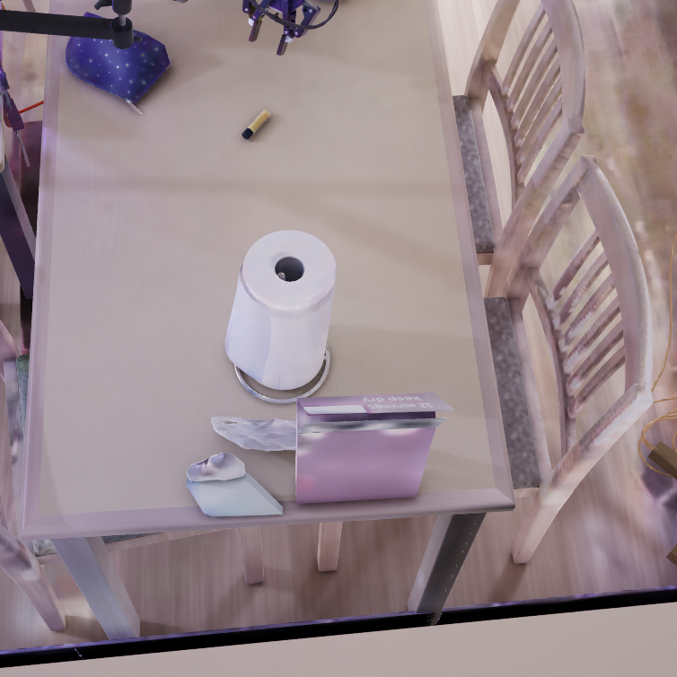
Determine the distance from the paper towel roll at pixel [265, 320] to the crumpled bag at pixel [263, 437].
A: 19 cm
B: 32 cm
A
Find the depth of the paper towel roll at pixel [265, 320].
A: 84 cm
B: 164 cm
B
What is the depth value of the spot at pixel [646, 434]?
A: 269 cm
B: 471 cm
A
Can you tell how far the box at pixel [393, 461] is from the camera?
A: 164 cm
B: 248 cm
A
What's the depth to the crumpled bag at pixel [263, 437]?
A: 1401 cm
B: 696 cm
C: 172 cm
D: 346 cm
C
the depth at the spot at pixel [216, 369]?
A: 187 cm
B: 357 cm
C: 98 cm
A
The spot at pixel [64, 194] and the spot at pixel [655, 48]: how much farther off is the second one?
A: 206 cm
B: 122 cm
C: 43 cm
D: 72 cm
B
